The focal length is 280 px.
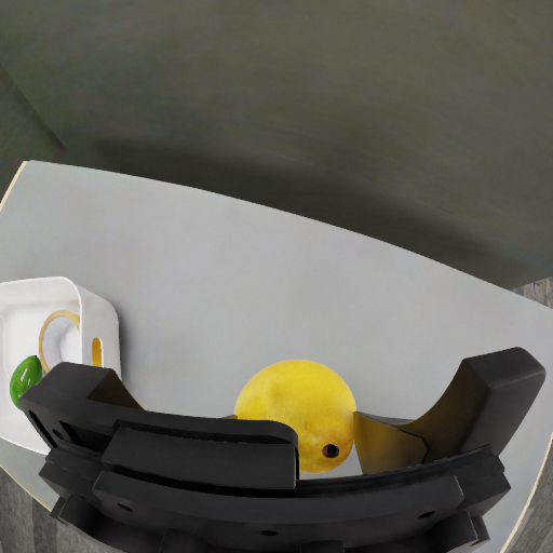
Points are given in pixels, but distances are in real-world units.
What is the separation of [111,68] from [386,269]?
0.611 meters

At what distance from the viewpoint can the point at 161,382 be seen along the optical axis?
299 millimetres

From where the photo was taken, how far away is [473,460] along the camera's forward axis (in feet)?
0.097

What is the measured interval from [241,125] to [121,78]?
27.7 cm

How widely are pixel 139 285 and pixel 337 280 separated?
252mm

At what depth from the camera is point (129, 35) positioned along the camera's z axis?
0.933 feet

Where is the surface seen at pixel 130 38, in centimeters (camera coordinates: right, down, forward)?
(-24.5, -39.9, 29.1)

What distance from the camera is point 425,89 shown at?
0.905 ft

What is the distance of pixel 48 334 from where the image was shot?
0.273 m

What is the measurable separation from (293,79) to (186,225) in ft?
0.889

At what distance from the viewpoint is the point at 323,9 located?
0.215 metres

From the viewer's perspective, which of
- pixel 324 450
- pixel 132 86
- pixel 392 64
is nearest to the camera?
pixel 324 450

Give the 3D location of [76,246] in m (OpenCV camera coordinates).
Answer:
(-0.303, -0.045, 0.339)

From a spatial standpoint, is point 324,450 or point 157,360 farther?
point 157,360

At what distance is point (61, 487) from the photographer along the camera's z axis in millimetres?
27

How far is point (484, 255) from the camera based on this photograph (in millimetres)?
593

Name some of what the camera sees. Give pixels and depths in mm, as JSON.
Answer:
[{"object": "yellow tape roll", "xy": [45, 345], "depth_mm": 269}]

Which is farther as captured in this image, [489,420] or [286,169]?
[286,169]
